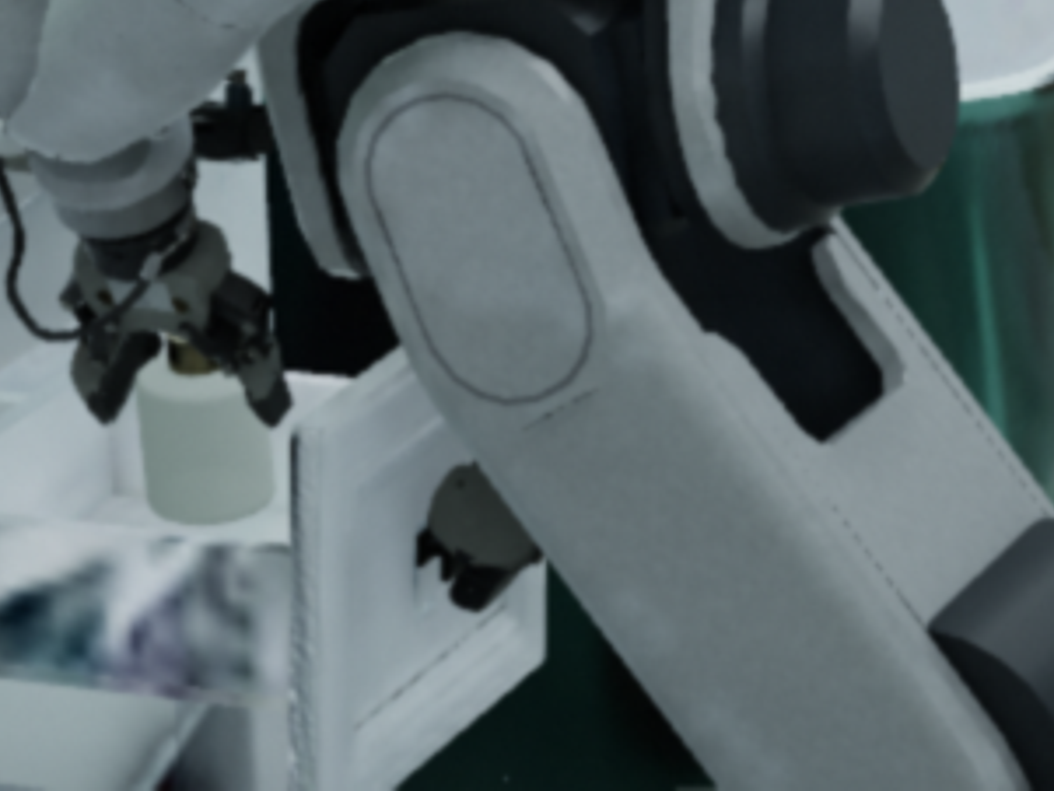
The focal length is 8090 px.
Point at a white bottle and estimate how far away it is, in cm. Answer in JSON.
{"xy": [201, 474], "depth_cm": 408.5}
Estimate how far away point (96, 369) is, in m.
4.086
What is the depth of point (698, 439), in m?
3.919
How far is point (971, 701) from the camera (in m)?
3.921
